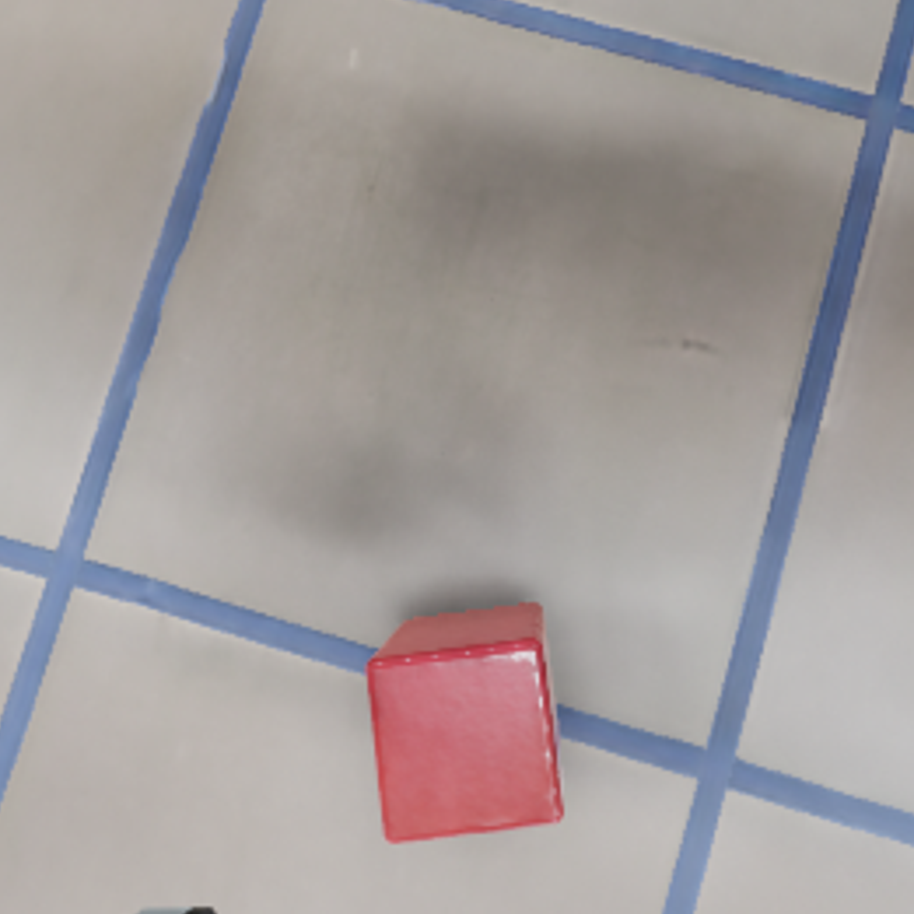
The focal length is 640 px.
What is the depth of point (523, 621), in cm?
19.5
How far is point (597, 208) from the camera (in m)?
0.23
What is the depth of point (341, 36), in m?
0.24
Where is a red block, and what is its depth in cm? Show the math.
Location: (435, 674)
Endpoints: (371, 734), (556, 712)
Size in the image = √((556 - 371)² + (734 - 712)²) = 186 px
Physical size ≈ 5.0 cm
Depth = focal length · physical size / size in the image = 640 · 5.0 / 186 = 17.2 cm
